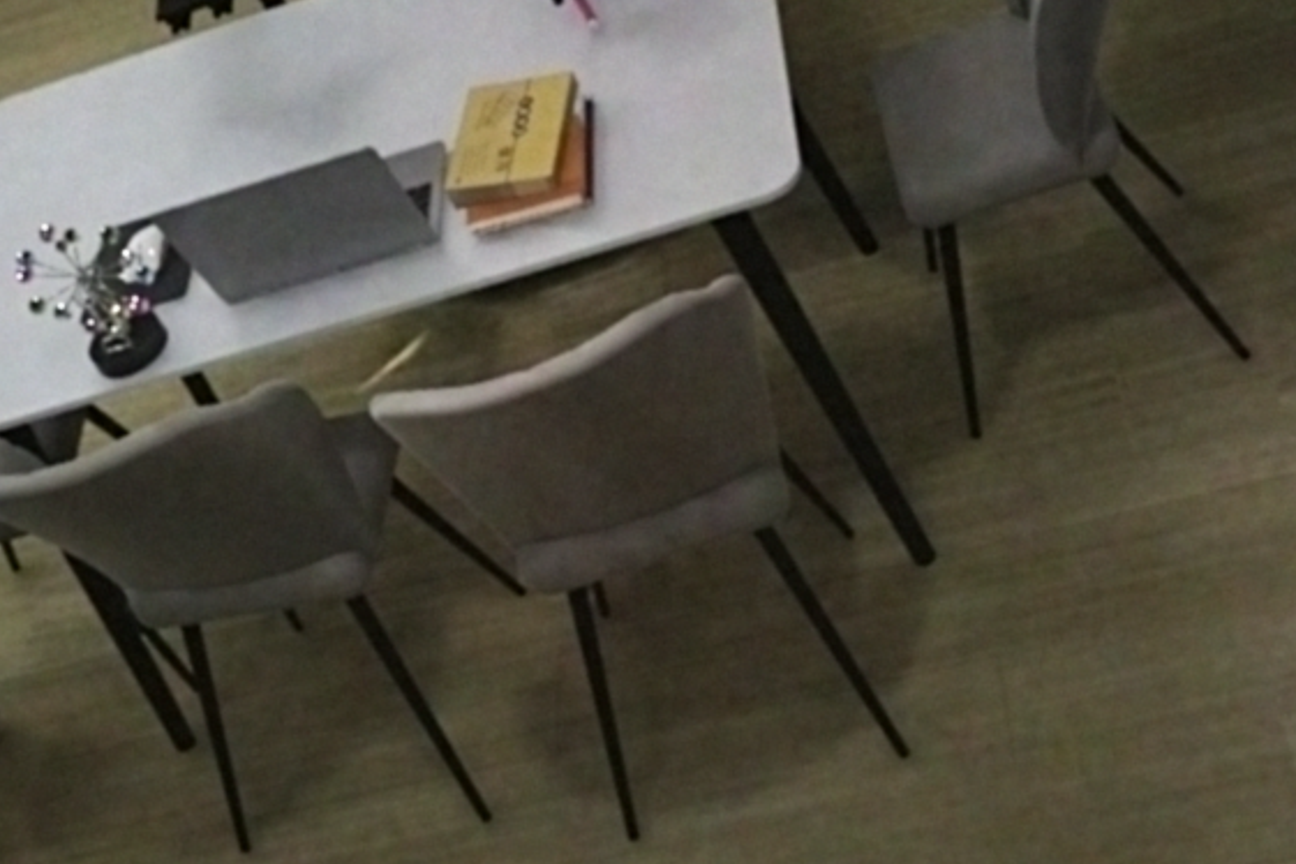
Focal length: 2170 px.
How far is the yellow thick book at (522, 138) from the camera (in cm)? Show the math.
Physical span ≈ 15.0 cm
Edges: (453, 150), (570, 131)
Apparent span = √((570 − 453)² + (150 − 131)²) = 119 px
Distance = focal length × physical span / apparent span = 2170 × 15.0 / 119 = 273.5 cm
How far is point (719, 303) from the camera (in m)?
2.362
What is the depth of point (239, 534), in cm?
267.4
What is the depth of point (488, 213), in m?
2.654
